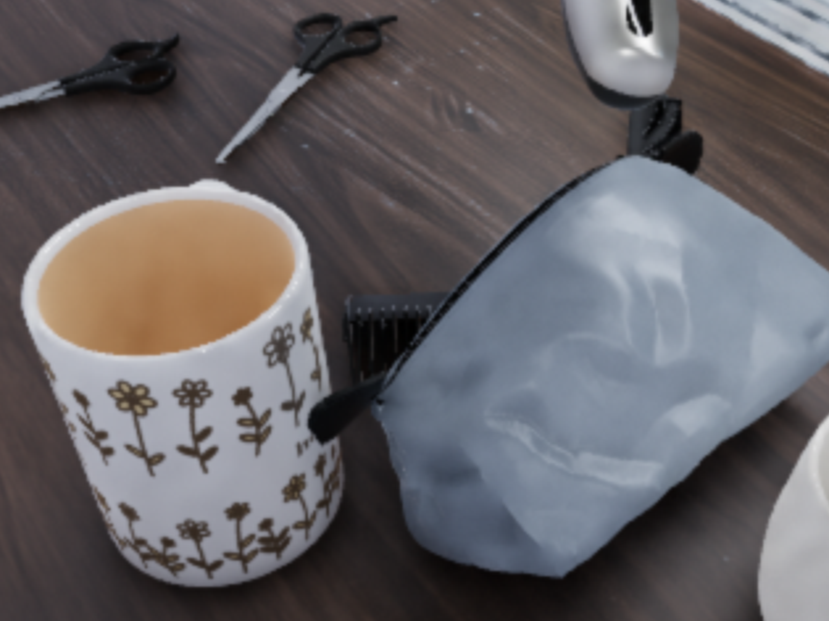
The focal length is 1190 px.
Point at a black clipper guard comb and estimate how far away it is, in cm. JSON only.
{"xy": [390, 303], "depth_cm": 51.2}
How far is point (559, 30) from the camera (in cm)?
71.1
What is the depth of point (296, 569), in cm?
42.3
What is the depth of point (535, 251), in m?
0.416
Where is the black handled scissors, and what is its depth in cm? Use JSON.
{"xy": [109, 80], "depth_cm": 65.0}
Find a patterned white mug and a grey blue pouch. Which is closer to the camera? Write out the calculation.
Patterned white mug: pixel (182, 438), depth ~ 36.0 cm
Grey blue pouch: pixel (651, 296), depth ~ 41.6 cm
Depths: 36.0 < 41.6
Closer: patterned white mug
